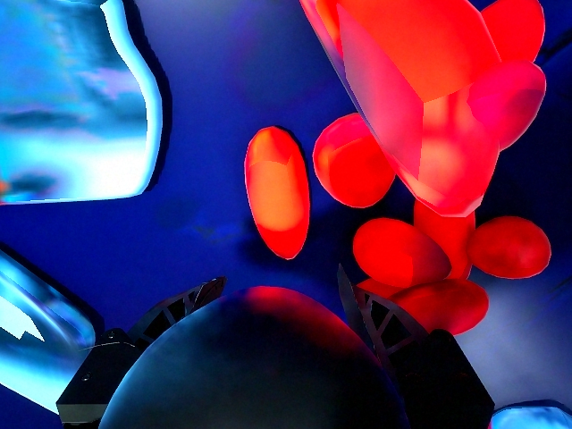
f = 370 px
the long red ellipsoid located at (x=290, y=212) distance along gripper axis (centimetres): 6.5
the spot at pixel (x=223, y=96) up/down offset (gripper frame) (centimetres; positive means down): -8.3
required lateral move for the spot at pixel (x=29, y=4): left
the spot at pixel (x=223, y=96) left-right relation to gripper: left
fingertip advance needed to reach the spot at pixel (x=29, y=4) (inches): 1.8
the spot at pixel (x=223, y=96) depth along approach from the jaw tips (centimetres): 7.4
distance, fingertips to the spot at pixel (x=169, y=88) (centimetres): 13.3
